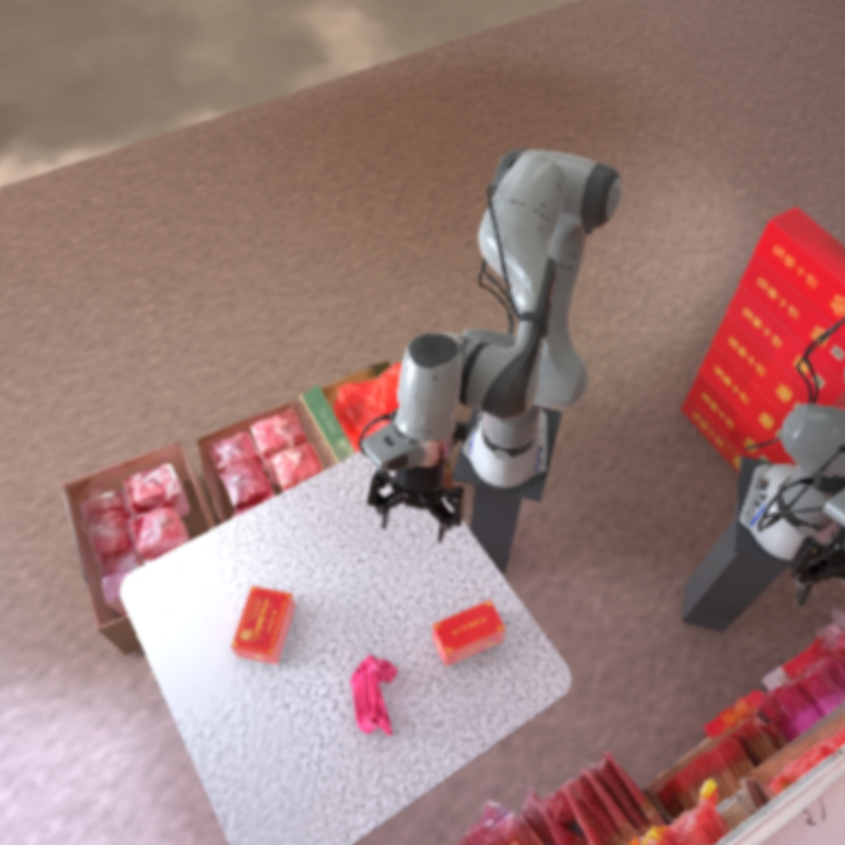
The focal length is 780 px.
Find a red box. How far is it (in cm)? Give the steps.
Location: (266, 638)
Endpoints: (253, 659), (274, 591)
Span in pixels = sqrt((274 - 253)^2 + (659 - 591)^2) = 71 px
Actual span ≈ 12.9 cm
Depth = focal length * actual span / span in pixels = 780 * 12.9 / 71 = 141.7 cm
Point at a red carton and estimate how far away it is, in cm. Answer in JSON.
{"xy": [761, 331], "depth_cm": 204.7}
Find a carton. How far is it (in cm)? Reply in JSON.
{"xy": [112, 632], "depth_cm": 192.4}
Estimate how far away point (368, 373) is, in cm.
230.9
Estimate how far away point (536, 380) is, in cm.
112.1
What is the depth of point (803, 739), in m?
1.374
